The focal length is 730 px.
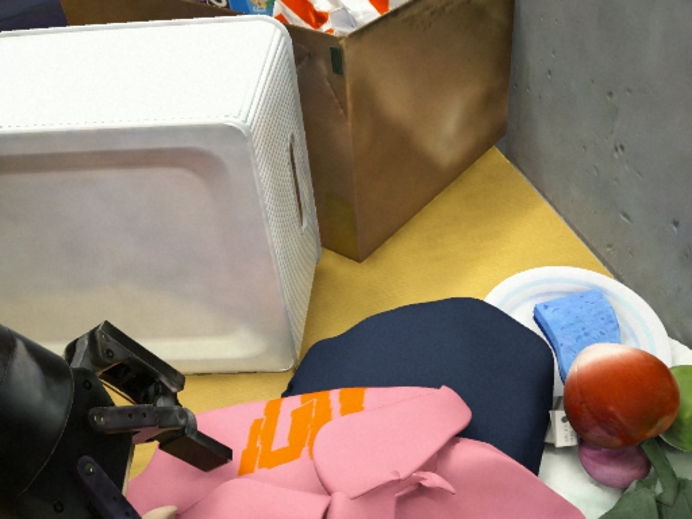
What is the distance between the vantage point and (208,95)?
537 millimetres

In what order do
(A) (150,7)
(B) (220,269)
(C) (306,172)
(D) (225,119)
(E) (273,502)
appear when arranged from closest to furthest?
1. (E) (273,502)
2. (D) (225,119)
3. (B) (220,269)
4. (C) (306,172)
5. (A) (150,7)

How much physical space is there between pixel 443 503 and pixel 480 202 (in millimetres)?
496

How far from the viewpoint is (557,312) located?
664mm

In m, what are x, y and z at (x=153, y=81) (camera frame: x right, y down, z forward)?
(-0.149, -0.137, 0.561)

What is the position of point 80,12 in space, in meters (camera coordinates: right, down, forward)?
(-0.329, -0.306, 0.899)

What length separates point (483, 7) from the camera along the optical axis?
0.816 m

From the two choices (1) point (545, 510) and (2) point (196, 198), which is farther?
(2) point (196, 198)

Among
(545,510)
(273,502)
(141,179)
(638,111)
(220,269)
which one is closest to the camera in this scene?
(273,502)

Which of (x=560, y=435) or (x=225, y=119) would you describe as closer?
(x=225, y=119)

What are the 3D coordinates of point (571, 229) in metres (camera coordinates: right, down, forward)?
(0.258, -0.035, 0.833)

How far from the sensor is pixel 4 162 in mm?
549

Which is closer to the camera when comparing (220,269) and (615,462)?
(615,462)

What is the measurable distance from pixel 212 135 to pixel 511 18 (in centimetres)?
50.8

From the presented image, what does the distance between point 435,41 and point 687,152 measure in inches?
11.23

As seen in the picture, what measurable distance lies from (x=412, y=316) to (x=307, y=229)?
0.176 meters

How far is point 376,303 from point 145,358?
395 mm

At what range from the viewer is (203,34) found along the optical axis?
617 mm

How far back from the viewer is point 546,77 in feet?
2.652

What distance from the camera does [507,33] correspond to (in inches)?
34.94

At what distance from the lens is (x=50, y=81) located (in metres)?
0.574

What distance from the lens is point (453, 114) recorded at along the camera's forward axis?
0.854 m

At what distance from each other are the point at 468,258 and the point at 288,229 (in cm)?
24.6
